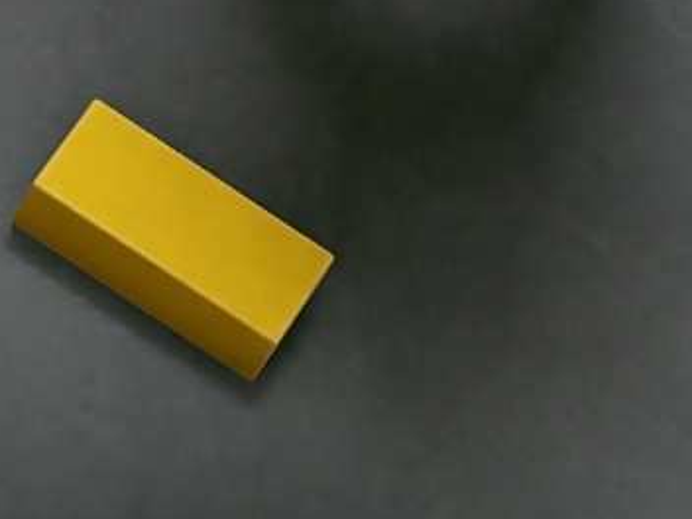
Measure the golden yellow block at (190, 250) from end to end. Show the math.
True size ≈ 5.7 cm
Endpoints: (51, 158), (294, 320)
Size in the image = √((294 - 51)² + (320 - 158)²) = 292 px
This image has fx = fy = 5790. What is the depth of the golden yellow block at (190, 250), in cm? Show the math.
Depth = focal length · true size / size in the image = 5790 · 5.7 / 292 = 113.0 cm
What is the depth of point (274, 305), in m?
1.137
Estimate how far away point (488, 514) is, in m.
1.143
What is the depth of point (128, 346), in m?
1.138
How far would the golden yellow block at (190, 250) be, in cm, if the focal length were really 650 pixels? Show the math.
Depth = focal length · true size / size in the image = 650 · 5.7 / 292 = 12.7 cm
